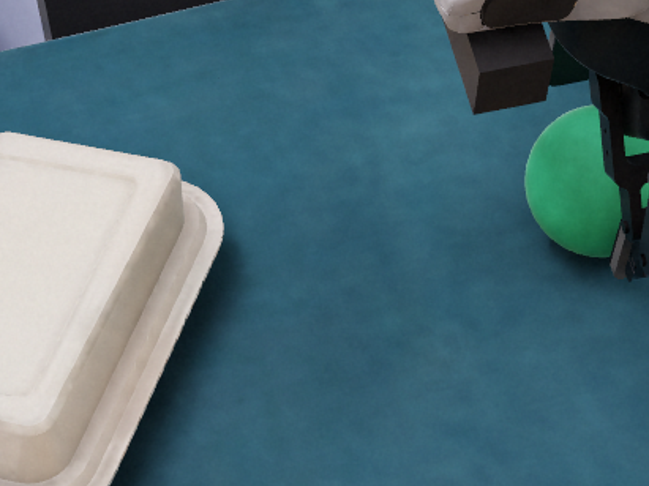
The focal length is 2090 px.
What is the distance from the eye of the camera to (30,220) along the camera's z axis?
810 millimetres

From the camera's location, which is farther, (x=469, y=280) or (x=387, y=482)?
(x=469, y=280)

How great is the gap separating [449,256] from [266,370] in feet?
0.308

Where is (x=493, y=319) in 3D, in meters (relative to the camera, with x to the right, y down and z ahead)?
(0.068, 0.031, 0.837)

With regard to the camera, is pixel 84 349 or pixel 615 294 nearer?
pixel 84 349

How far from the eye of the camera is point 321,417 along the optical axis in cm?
80.9

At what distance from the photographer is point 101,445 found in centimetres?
76.9

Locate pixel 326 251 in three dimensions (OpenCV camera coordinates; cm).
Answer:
(0.1, 0.4, 86.7)

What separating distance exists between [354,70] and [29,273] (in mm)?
214

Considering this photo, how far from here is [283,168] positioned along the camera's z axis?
0.901m

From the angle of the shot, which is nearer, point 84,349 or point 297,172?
point 84,349

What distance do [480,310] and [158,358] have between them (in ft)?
0.441

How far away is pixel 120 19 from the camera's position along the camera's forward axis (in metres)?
1.033

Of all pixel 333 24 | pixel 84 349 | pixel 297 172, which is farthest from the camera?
pixel 333 24

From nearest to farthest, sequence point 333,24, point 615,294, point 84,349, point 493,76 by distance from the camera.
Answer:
1. point 493,76
2. point 84,349
3. point 615,294
4. point 333,24

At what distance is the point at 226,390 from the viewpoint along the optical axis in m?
0.821

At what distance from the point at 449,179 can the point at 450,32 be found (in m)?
0.198

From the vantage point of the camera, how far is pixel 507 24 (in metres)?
0.669

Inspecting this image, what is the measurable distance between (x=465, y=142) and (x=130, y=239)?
177mm

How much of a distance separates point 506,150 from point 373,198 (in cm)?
6.3

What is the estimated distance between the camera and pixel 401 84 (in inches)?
36.69

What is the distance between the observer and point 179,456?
2.625 feet

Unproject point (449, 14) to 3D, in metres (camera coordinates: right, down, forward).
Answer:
(0.040, -0.072, 0.661)
